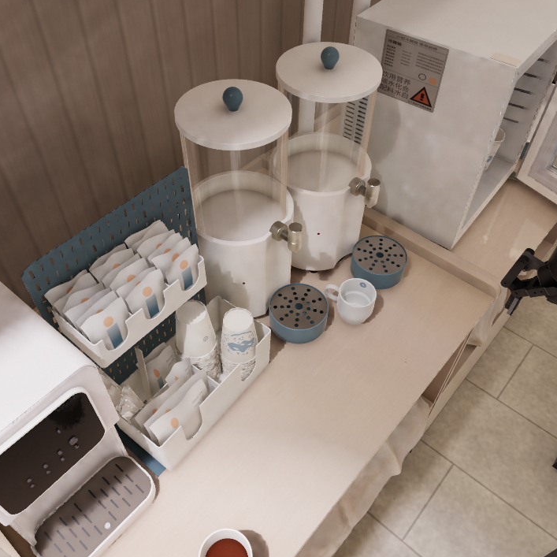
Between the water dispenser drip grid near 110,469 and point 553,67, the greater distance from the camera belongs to point 553,67.
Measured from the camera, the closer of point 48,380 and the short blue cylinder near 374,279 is point 48,380.
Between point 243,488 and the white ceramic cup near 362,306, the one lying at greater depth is the white ceramic cup near 362,306.
